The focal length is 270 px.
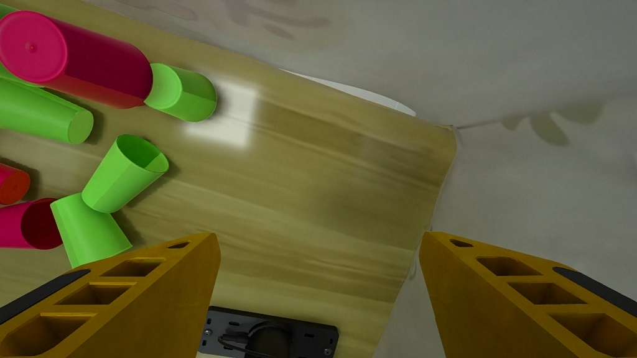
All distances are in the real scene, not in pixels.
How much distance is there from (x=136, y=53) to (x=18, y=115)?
0.161m

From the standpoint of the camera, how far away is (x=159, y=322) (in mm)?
65

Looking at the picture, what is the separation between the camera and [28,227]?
1.116 feet

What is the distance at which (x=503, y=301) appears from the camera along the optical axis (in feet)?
0.187

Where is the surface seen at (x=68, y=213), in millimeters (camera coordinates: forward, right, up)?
(301, -281, -39)

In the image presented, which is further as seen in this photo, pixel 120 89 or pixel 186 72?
pixel 186 72

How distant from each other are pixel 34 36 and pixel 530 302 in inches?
10.50

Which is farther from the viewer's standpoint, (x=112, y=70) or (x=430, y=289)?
(x=112, y=70)

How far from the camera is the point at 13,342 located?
0.047m

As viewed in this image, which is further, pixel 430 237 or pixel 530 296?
pixel 430 237

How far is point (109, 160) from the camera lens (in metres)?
0.288

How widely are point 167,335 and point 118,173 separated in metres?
0.287

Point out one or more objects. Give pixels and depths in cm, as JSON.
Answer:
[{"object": "green cup", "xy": [139, 158], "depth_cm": 33.8}, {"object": "pink cup", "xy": [73, 59], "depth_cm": 17.0}]

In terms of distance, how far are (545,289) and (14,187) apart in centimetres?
48.0

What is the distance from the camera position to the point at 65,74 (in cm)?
17.0

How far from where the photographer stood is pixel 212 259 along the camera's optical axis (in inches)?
3.72

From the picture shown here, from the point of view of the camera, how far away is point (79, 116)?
0.299 meters

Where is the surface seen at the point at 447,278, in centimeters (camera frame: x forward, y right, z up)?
(8.1, 3.9, -3.0)
